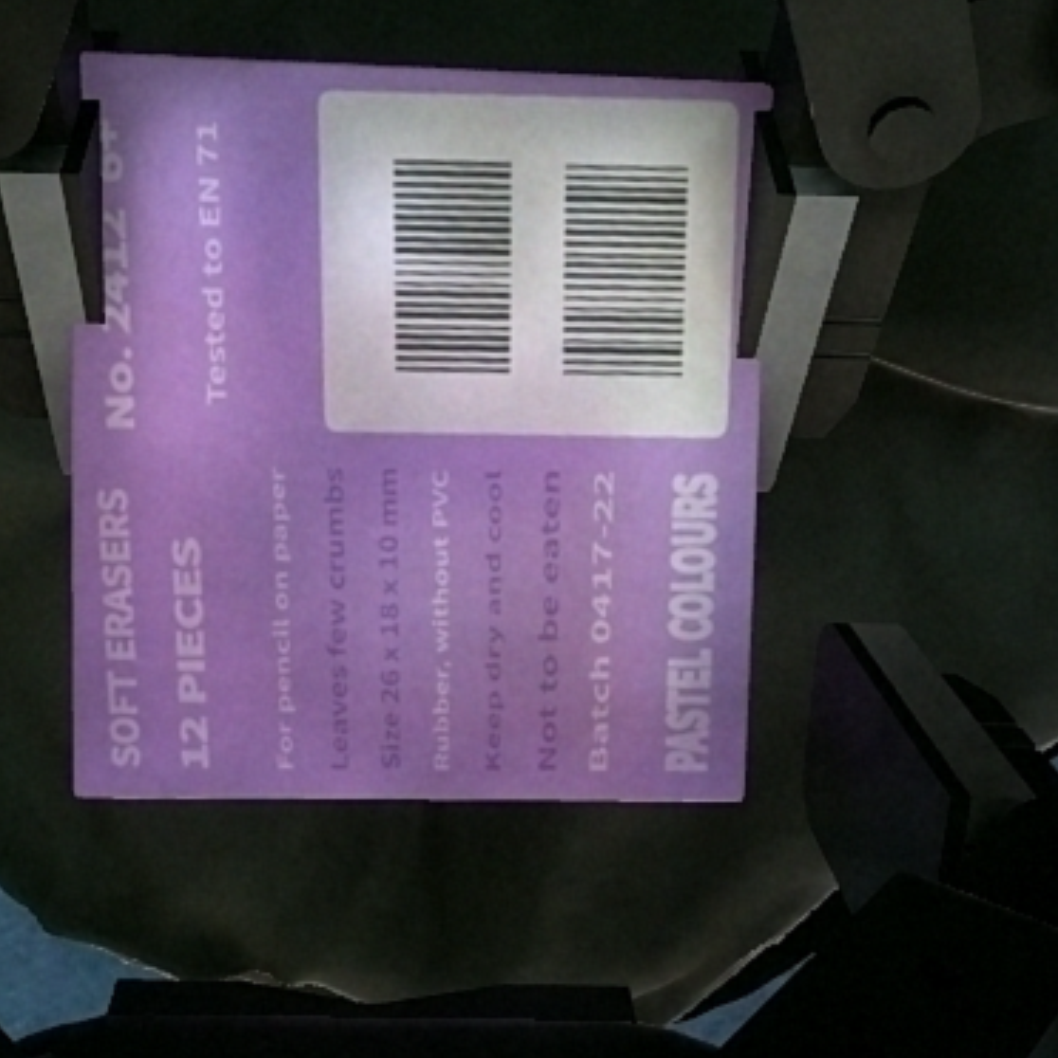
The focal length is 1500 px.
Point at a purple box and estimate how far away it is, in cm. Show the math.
Pixel: (439, 351)
Edge pixels: (398, 798), (426, 68)
Apparent size = sqrt((426 - 398)**2 + (798 - 68)**2) = 731 px
Physical size ~ 6.6 cm
Depth = focal length * physical size / apparent size = 1500 * 6.6 / 731 = 13.5 cm
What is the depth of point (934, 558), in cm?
25.5
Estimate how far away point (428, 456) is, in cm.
13.4
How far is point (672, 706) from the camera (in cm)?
13.9
